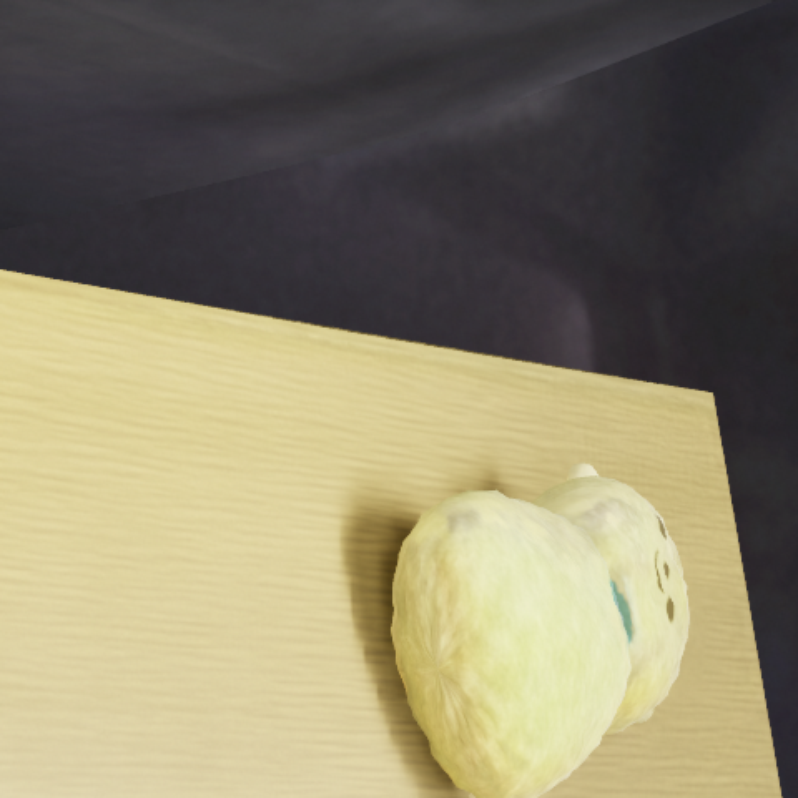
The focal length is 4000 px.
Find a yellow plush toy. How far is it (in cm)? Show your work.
Position in the image: (569, 649)
Endpoints: (510, 498), (576, 767)
Apparent span = sqrt((576 - 510)**2 + (767 - 498)**2) = 277 px
Physical span ~ 13.0 cm
Depth = focal length * physical span / apparent span = 4000 * 13.0 / 277 = 187.7 cm
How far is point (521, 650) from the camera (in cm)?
183.4
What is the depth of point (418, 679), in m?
1.853
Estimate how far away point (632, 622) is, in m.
1.908
